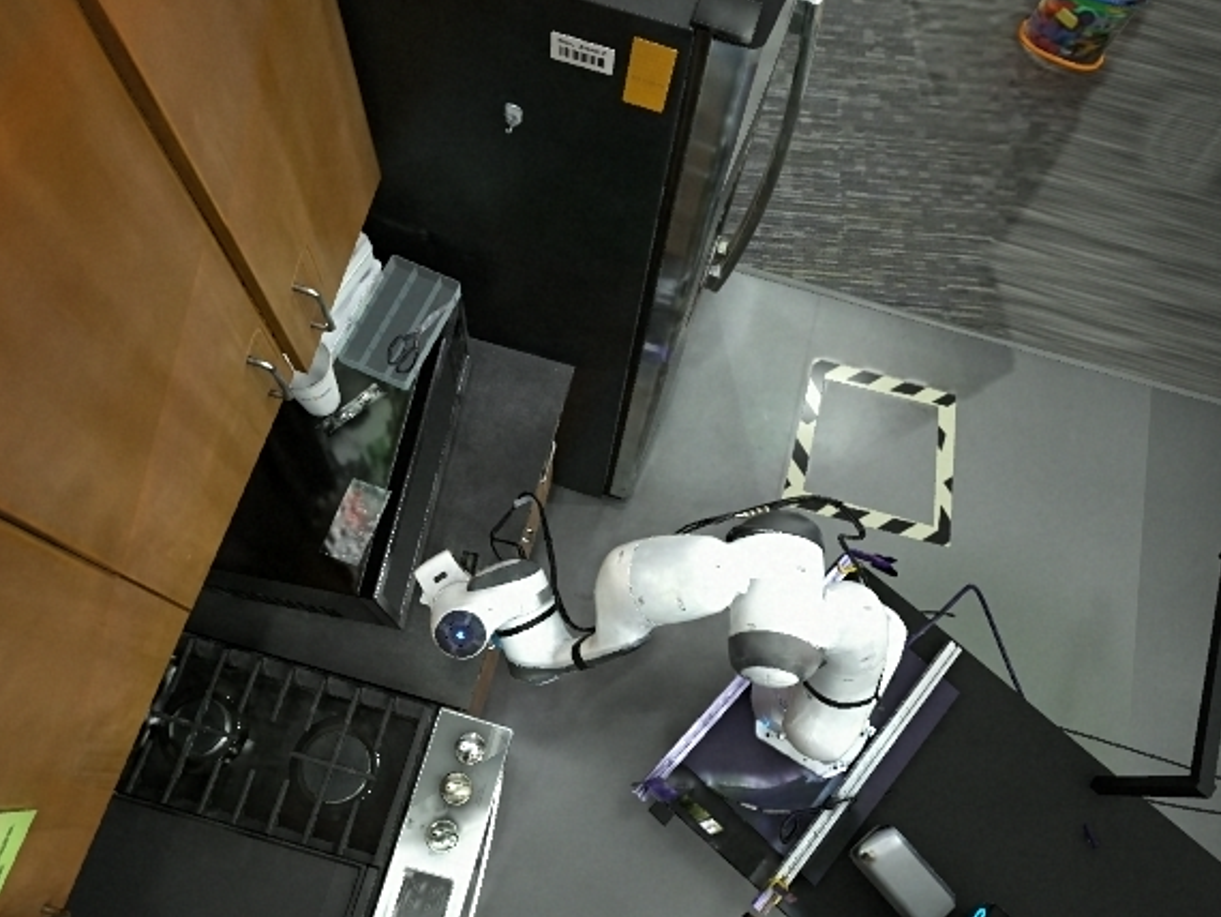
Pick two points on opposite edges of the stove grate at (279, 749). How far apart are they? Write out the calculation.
Real span ~ 43.0 cm
Opposite edges: (152, 712), (406, 787)
Span in pixels = sqrt((406 - 152)**2 + (787 - 712)**2) = 265 px
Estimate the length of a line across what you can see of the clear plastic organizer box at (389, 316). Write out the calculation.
Real span ~ 13.1 cm
Opposite edges: (364, 302), (434, 341)
Span in pixels = sqrt((434 - 364)**2 + (341 - 302)**2) = 80 px
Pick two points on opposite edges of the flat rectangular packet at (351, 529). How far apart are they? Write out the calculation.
Real span ~ 12.4 cm
Opposite edges: (338, 559), (372, 484)
Span in pixels = sqrt((372 - 338)**2 + (559 - 484)**2) = 82 px
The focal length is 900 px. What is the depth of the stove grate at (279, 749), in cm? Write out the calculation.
Depth = focal length * real span / span in pixels = 900 * 43.0 / 265 = 146.0 cm
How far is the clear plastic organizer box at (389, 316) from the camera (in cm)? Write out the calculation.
Depth = focal length * real span / span in pixels = 900 * 13.1 / 80 = 147.4 cm
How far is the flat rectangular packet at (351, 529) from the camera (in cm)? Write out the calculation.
Depth = focal length * real span / span in pixels = 900 * 12.4 / 82 = 136.1 cm
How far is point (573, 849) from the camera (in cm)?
231.2
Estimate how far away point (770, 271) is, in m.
2.914
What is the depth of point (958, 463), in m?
2.737
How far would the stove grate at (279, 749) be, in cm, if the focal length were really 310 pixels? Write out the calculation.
Depth = focal length * real span / span in pixels = 310 * 43.0 / 265 = 50.3 cm
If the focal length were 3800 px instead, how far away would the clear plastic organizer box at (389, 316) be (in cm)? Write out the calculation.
Depth = focal length * real span / span in pixels = 3800 * 13.1 / 80 = 622.2 cm
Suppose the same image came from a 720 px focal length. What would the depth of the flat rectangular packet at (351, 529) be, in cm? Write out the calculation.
Depth = focal length * real span / span in pixels = 720 * 12.4 / 82 = 108.9 cm
